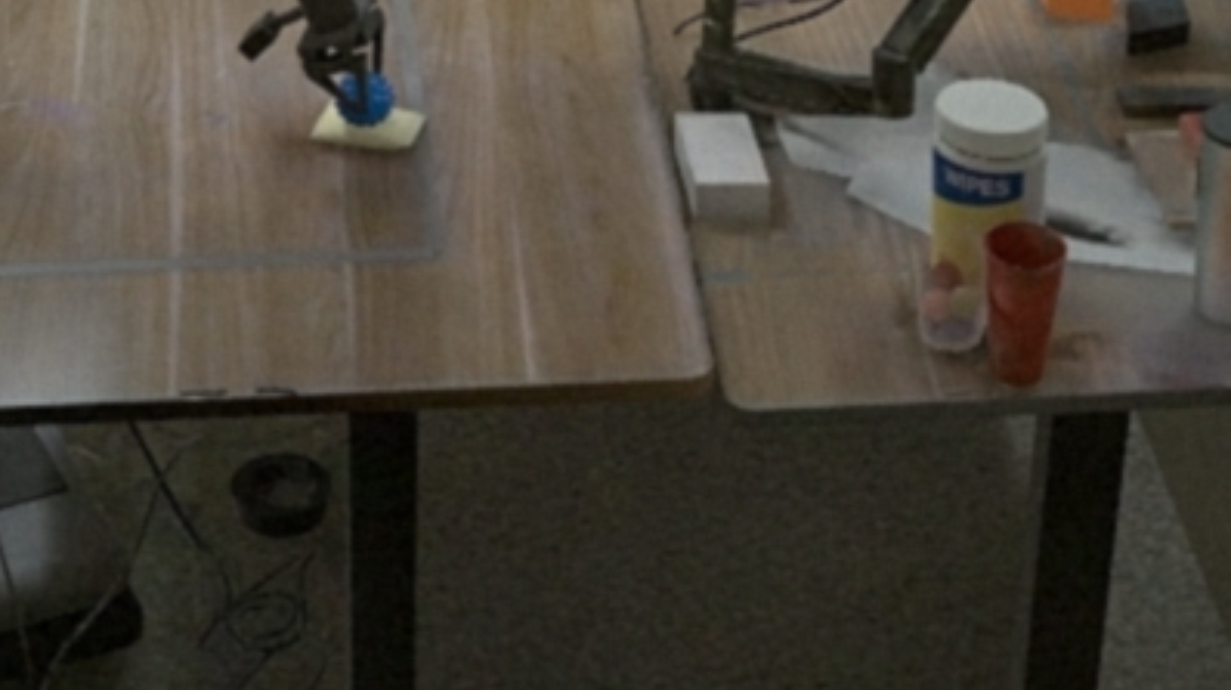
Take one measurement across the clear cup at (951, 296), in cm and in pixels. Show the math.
Real span: about 12.6 cm
Edges: (951, 222), (951, 349)
Span in pixels = 349 - 222 = 127 px
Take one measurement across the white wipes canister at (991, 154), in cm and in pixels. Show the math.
Real span: about 11.4 cm
Edges: (931, 154), (1048, 154)
Span in pixels = 1048 - 931 = 117 px
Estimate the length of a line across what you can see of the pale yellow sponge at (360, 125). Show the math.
Real span: about 10.6 cm
Edges: (318, 122), (417, 131)
Span in pixels = sqrt((417 - 318)^2 + (131 - 122)^2) = 99 px
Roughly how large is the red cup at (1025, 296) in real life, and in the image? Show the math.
Real span: about 16.1 cm
Edges: (1025, 220), (1025, 386)
Span in pixels = 386 - 220 = 166 px
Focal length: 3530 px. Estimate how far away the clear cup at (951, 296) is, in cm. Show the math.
Depth = focal length * real span / span in pixels = 3530 * 12.6 / 127 = 350.2 cm
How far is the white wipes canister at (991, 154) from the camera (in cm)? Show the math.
Depth = focal length * real span / span in pixels = 3530 * 11.4 / 117 = 343.9 cm
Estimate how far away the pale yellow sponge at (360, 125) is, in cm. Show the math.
Depth = focal length * real span / span in pixels = 3530 * 10.6 / 99 = 378.0 cm
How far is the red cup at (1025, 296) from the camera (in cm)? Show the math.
Depth = focal length * real span / span in pixels = 3530 * 16.1 / 166 = 342.4 cm
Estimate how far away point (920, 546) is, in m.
4.544
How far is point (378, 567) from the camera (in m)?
3.513
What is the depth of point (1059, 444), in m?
3.560
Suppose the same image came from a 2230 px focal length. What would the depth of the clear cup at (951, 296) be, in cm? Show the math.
Depth = focal length * real span / span in pixels = 2230 * 12.6 / 127 = 221.2 cm
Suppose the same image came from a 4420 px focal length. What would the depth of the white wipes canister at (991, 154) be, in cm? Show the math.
Depth = focal length * real span / span in pixels = 4420 * 11.4 / 117 = 430.7 cm
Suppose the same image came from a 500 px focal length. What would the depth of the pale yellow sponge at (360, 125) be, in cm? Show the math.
Depth = focal length * real span / span in pixels = 500 * 10.6 / 99 = 53.5 cm
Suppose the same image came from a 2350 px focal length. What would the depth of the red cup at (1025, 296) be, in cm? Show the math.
Depth = focal length * real span / span in pixels = 2350 * 16.1 / 166 = 227.9 cm
